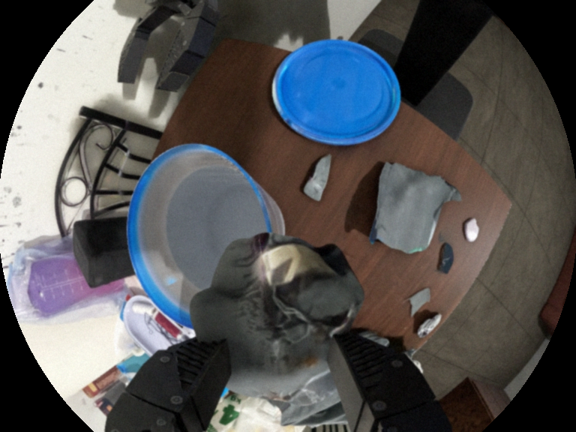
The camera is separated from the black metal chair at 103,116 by 21 cm.
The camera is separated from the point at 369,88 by 23 cm.
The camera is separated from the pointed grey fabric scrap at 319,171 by 26 cm.
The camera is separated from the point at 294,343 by 9 cm.
